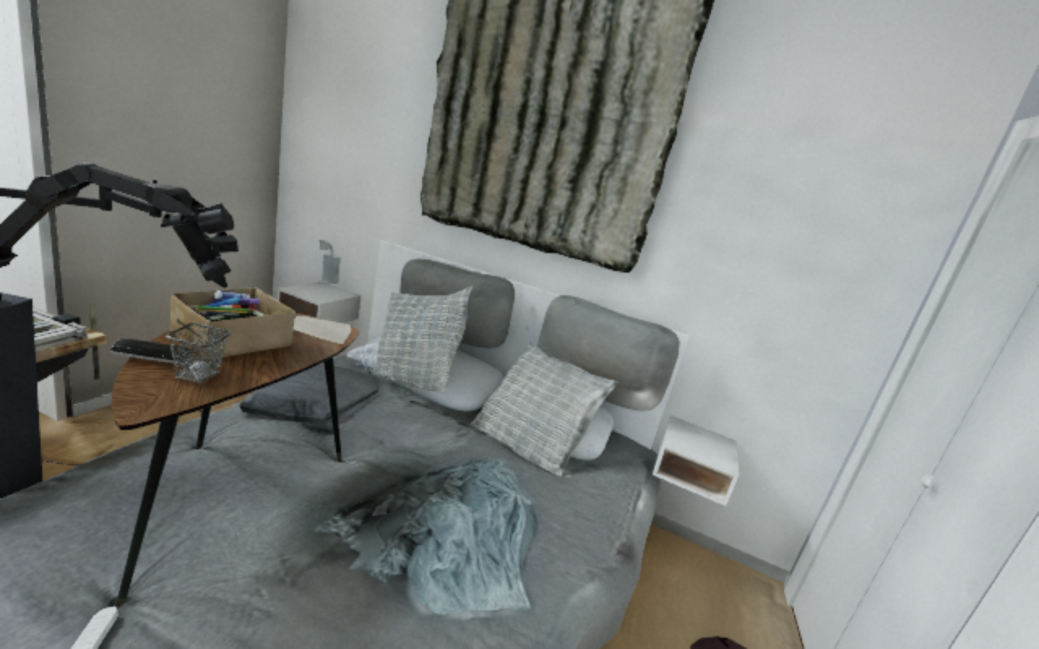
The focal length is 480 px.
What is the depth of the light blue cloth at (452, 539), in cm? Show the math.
Real size ≈ 55.8 cm
Edge pixels: (340, 539), (534, 539)
Apparent size = 534 - 340 = 194 px
Distance from the camera = focal length * real size / apparent size = 480 * 55.8 / 194 = 138.1 cm
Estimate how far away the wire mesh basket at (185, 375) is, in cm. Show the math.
Real size ≈ 13.7 cm
Edge pixels: (188, 380), (201, 324)
Apparent size = sqrt((201 - 188)^2 + (380 - 324)^2) = 57 px
Distance from the camera = focal length * real size / apparent size = 480 * 13.7 / 57 = 115.4 cm
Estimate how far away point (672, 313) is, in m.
2.169
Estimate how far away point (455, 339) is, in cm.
200.4
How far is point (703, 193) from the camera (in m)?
2.019
